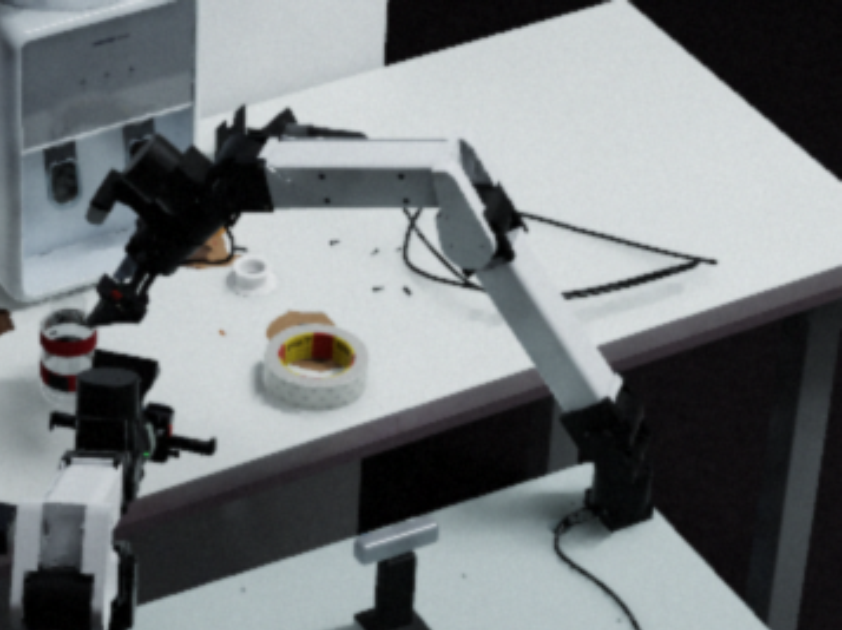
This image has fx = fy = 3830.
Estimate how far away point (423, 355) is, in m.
4.255
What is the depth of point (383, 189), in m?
3.858
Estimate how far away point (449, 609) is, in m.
3.903
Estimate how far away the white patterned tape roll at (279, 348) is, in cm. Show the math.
Actual size ≈ 11.3 cm
Opposite edges: (264, 366), (367, 366)
Apparent size = 367 - 264 = 103 px
Depth = focal length · actual size / apparent size = 3830 · 11.3 / 103 = 420.2 cm
